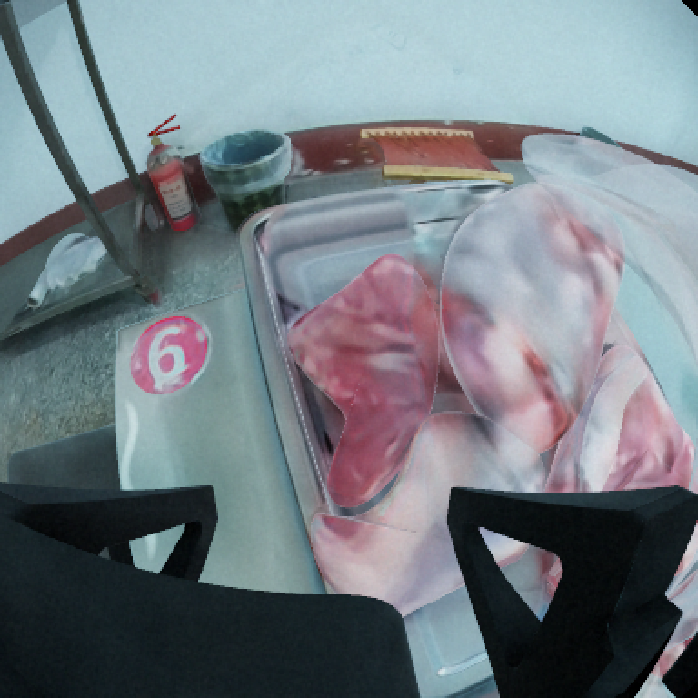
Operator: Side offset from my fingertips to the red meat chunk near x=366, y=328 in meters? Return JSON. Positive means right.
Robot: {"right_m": 0.019}
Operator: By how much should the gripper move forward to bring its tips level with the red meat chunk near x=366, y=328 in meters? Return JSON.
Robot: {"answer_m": 0.109}
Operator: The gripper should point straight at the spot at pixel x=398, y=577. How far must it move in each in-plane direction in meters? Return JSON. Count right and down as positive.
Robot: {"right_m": 0.032, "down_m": 0.062}
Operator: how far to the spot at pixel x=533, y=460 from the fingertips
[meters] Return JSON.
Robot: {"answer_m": 0.132}
